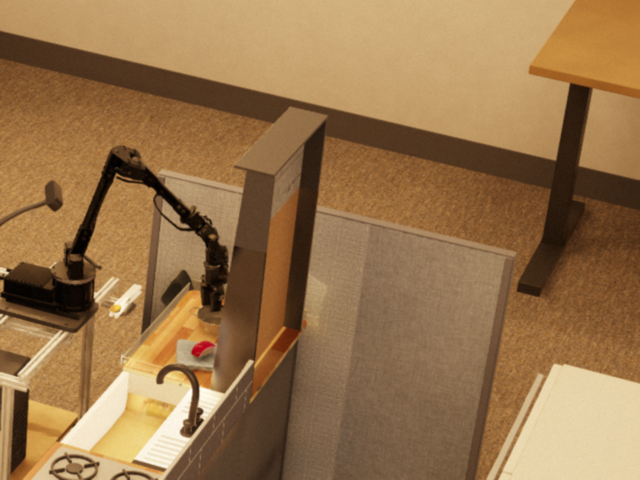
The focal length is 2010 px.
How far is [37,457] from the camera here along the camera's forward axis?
15.072ft

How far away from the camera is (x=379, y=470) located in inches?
185.09

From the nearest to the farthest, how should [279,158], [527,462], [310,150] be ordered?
[527,462] < [279,158] < [310,150]

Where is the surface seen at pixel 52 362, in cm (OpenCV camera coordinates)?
(-70.8, 32.5, 529.8)

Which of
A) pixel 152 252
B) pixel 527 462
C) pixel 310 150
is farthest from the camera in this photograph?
pixel 152 252

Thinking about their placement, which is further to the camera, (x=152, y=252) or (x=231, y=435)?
(x=152, y=252)

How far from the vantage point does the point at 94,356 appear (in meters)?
5.352

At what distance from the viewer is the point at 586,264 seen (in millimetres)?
6155

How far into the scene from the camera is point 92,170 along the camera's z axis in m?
6.366

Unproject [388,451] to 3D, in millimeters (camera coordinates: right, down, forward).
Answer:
(160, 492, 4676)

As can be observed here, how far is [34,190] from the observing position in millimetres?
6195

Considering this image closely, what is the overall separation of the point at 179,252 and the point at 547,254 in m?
1.777

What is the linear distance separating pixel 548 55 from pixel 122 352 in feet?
4.802

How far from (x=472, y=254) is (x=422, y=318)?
0.200 meters

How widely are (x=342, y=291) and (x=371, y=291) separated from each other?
6.7 centimetres

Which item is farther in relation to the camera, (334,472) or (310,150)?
(334,472)

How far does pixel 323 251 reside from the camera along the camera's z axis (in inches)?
178.82

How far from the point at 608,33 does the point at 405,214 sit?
0.900 metres

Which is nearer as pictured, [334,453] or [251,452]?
[251,452]

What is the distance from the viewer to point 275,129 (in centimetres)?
419.4

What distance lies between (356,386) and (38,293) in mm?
768

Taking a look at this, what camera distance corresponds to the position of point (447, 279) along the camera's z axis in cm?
447.8

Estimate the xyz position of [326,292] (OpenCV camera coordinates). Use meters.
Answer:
(0.014, 0.119, 4.577)
